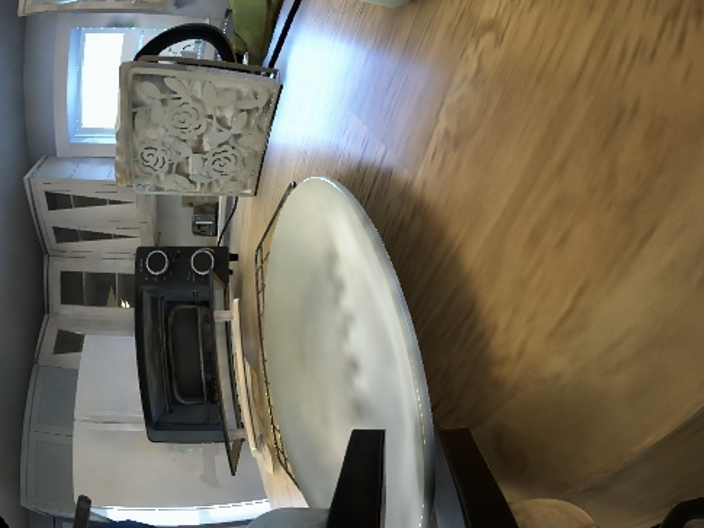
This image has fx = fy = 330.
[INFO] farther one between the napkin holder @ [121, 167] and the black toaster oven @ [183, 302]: The black toaster oven.
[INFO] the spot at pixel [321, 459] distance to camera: 16.0cm.
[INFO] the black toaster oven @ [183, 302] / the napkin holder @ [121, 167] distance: 49.2cm.
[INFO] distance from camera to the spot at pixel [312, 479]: 15.7cm.
